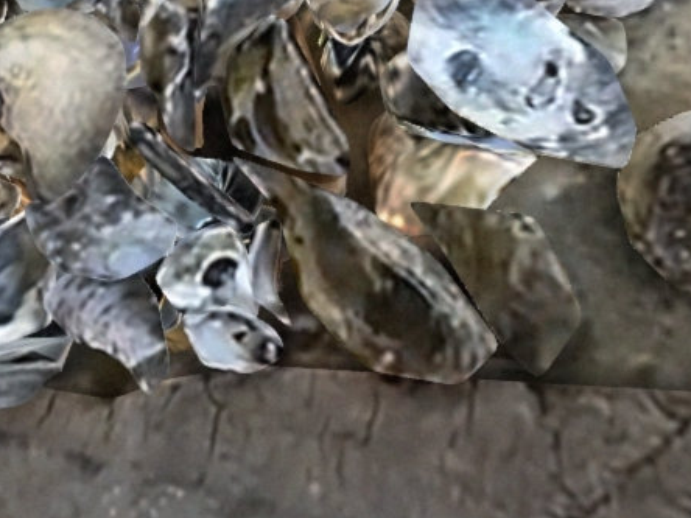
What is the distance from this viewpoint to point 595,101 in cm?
22.1

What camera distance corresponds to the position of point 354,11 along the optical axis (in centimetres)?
26.6

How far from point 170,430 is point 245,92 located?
0.10 metres

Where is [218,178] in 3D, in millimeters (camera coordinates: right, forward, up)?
(-38, 248, 24)

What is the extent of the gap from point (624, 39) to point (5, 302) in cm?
20.0

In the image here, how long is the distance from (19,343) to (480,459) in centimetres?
12.6

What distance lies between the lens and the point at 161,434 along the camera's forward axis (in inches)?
8.95

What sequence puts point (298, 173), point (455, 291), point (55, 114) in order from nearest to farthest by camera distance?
point (55, 114) < point (455, 291) < point (298, 173)

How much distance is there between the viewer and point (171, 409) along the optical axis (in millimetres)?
230

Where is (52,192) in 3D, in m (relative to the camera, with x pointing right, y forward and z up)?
(-0.071, 0.193, 0.016)

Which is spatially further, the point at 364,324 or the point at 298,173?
the point at 298,173

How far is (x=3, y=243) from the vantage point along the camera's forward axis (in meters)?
0.24

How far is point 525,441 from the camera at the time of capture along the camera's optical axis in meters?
0.21

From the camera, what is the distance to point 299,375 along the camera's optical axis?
0.763ft

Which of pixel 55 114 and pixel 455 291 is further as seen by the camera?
pixel 455 291

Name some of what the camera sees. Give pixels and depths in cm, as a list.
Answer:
- white oyster shell (512, 47): 23.4 cm

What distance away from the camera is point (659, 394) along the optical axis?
0.22 metres

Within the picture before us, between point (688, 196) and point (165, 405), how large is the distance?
15.0cm
